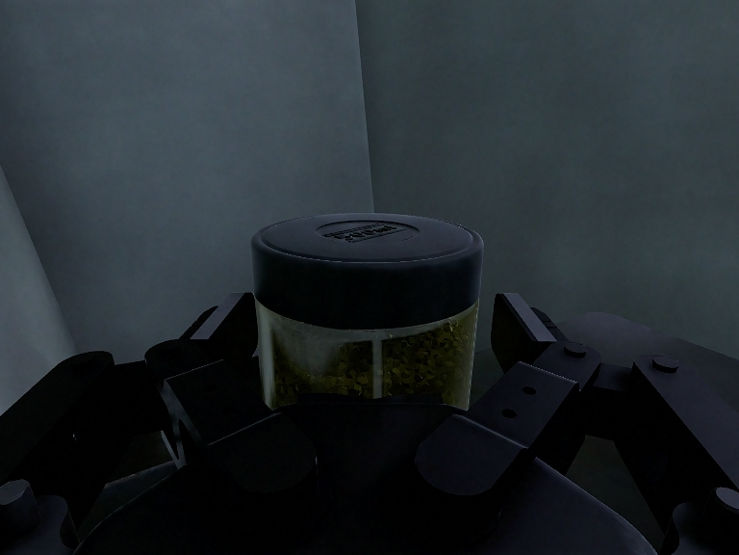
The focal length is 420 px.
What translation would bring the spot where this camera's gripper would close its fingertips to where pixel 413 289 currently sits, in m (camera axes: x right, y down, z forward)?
(0.011, -0.009, -0.030)

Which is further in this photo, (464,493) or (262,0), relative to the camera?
(262,0)

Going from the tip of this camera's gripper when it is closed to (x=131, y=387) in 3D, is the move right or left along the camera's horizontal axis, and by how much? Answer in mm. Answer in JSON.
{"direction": "left", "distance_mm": 58}

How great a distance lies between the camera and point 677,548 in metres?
0.06

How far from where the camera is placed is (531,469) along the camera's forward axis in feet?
0.23

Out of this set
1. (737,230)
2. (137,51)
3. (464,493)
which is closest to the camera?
(464,493)

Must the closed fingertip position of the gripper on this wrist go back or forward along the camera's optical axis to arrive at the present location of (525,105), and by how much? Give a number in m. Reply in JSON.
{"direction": "forward", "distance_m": 0.902}

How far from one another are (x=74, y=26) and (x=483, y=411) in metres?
1.59

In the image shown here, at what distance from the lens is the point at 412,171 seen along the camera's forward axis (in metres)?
1.55

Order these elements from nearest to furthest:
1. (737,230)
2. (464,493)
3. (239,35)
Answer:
(464,493) < (737,230) < (239,35)

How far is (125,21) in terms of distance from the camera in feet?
4.09

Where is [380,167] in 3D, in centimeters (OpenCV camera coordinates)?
(4.8, -46.0, 173.2)

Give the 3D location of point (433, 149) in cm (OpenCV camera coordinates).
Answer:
(21.9, -43.5, 141.3)

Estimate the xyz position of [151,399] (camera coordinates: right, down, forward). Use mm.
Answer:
(-53, 30, 102)

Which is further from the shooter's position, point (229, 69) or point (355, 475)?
point (229, 69)

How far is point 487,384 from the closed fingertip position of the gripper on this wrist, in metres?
0.14

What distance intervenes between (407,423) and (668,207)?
0.98m

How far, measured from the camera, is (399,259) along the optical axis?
0.13 meters

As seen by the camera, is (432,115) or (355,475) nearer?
(355,475)

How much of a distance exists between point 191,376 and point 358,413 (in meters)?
0.04

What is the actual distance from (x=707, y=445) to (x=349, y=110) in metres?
1.76

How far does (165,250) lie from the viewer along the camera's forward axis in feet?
4.87

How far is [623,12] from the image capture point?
812 mm

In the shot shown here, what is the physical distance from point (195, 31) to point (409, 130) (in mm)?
766

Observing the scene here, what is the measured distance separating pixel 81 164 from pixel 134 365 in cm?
149.3

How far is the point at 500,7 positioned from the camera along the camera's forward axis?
1.04 m

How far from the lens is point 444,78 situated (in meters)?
1.28
